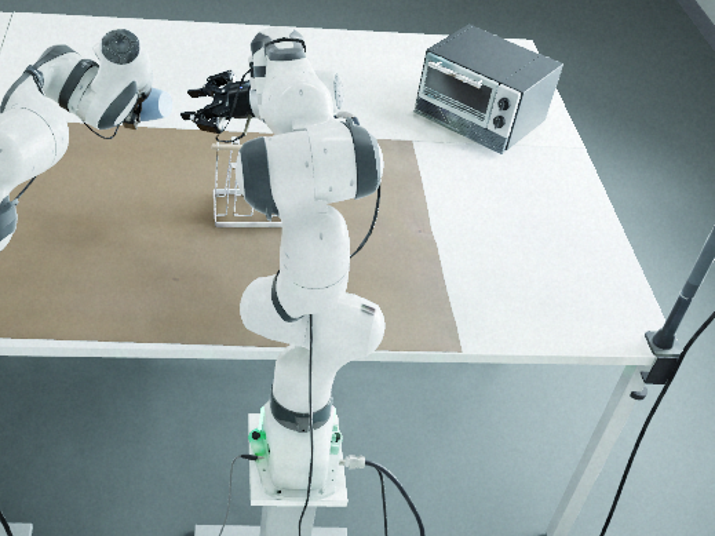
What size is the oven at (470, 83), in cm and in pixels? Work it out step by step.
Real size ≈ 37.1 cm
Edges: (423, 63), (546, 115)
Apparent size = √((546 − 423)² + (115 − 63)²) = 134 px
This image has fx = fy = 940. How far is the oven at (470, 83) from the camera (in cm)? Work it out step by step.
Distance from the camera = focal length × real size ÷ apparent size = 940 × 37.1 ÷ 134 = 260.3 cm
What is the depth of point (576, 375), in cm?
297.6
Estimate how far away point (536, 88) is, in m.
2.40
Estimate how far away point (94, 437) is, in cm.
266.0
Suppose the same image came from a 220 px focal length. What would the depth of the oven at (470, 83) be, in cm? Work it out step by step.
Distance from the camera = focal length × real size ÷ apparent size = 220 × 37.1 ÷ 134 = 60.9 cm
